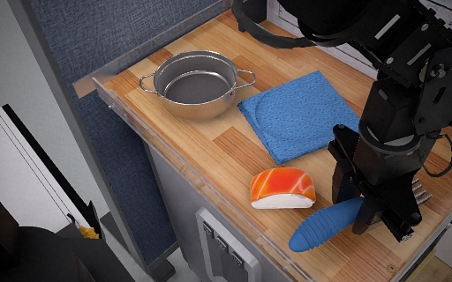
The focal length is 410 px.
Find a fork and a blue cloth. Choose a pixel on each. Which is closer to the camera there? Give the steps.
Fork: pixel (324, 226), depth ≈ 34.2 cm
Blue cloth: pixel (286, 133), depth ≈ 45.9 cm
Depths: 34.2 < 45.9
Closer: fork
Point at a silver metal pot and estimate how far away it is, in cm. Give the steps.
Pixel: (187, 93)
Edge pixels: (166, 110), (224, 55)
Span in pixels = √((224 - 166)² + (110 - 55)²) = 80 px
Physical span ≈ 10.2 cm
Depth = focal length × physical span / span in pixels = 410 × 10.2 / 80 = 52.3 cm
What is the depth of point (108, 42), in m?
0.508
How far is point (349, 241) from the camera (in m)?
0.374
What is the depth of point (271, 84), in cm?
51.9
